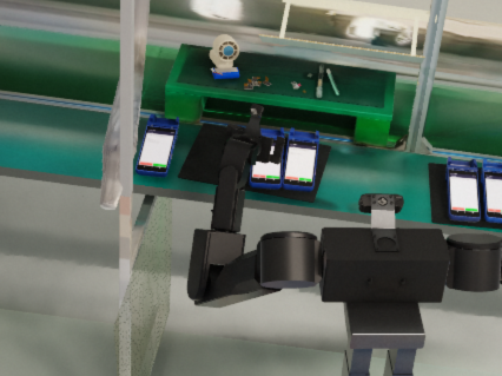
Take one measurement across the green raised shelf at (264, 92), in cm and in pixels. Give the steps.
Real span: about 60.8 cm
Edge pixels: (167, 79), (393, 110)
Span in the image = sqrt((393 - 167)^2 + (110 - 79)^2) = 228 px
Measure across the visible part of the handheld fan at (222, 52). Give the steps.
Real span: about 9.5 cm
Edge pixels: (216, 66), (231, 36)
Span in the image = sqrt((231 - 216)^2 + (66 - 36)^2) = 34 px
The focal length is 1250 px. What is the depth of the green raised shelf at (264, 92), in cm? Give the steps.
Distance from the camera = focal length * real span / span in the image = 1250 * 60.8 / 228 = 333.3 cm
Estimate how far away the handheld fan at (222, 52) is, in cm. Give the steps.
Distance from the camera = focal length * real span / span in the image = 1250 * 9.5 / 34 = 349.3 cm
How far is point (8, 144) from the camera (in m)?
3.188
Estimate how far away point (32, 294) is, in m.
3.766
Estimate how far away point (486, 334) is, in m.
3.863
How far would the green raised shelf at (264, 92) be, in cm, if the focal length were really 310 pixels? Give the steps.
Distance from the camera = focal length * real span / span in the image = 310 * 60.8 / 228 = 82.7 cm
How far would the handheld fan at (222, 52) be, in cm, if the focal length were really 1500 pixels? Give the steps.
Distance from the camera = focal length * real span / span in the image = 1500 * 9.5 / 34 = 419.1 cm
